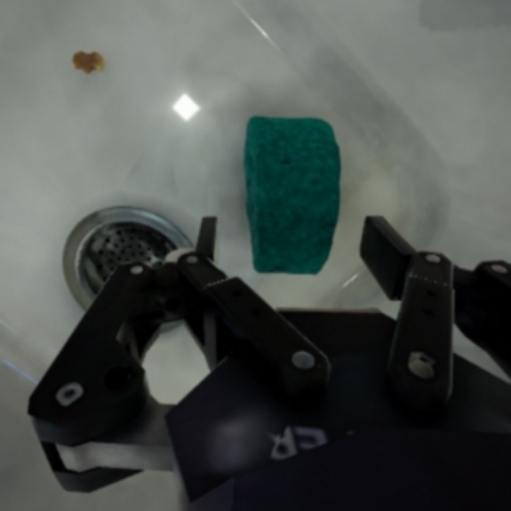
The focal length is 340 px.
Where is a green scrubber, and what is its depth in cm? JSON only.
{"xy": [303, 157], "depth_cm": 16.2}
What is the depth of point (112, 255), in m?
0.29
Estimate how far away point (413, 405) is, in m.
0.07
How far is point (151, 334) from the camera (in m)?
0.12
